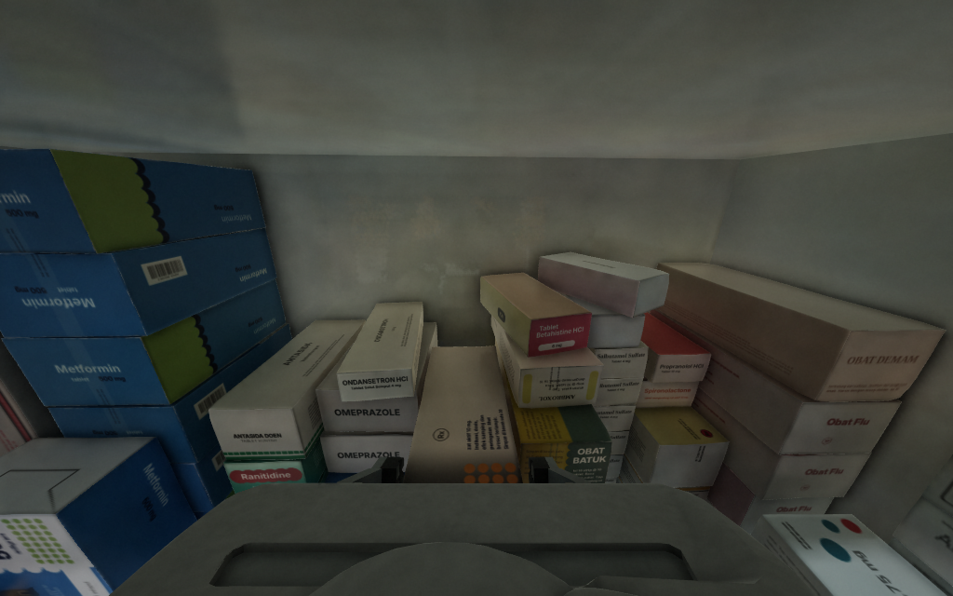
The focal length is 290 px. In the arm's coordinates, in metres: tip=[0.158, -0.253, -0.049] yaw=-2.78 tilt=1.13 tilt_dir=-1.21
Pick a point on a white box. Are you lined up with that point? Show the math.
White box: at (673, 399)
Where the gripper would land if lowered vertically: (466, 478)
Offset right in the picture ~ 0.223 m
Offset up in the picture ~ 0.126 m
Picture right, in the arm's axes = (cos(yaw), sin(yaw)) = (cos(-2.78), sin(-2.78)) = (-0.935, -0.354)
Picture up, in the arm's axes = (-sin(yaw), cos(yaw)) = (0.354, -0.935)
Move = offset right * picture right + offset up * picture up = 0.223 * (-0.935, -0.354) + 0.126 * (0.354, -0.935) = (-0.164, -0.197) m
Goal = tip + move = (0.158, -0.253) + (-0.164, -0.197) = (-0.006, -0.450) m
Distance to move = sqrt((-0.164)**2 + (-0.197)**2) = 0.256 m
Lined up (within 0.02 m)? 0.256 >= 0.02, so no
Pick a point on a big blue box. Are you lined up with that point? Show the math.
Big blue box: at (128, 379)
Where the gripper would land if lowered vertically: (466, 478)
Offset right in the picture ~ -0.269 m
Offset up in the picture ~ 0.058 m
Picture right, in the arm's axes = (cos(yaw), sin(yaw)) = (cos(-2.78), sin(-2.78)) = (-0.935, -0.354)
Picture up, in the arm's axes = (-sin(yaw), cos(yaw)) = (0.354, -0.935)
Move = offset right * picture right + offset up * picture up = -0.269 * (-0.935, -0.354) + 0.058 * (0.354, -0.935) = (0.272, 0.041) m
Goal = tip + move = (0.158, -0.253) + (0.272, 0.041) = (0.430, -0.212) m
Distance to move = sqrt(0.272**2 + 0.041**2) = 0.275 m
Lined up (within 0.02 m)? 0.275 >= 0.02, so no
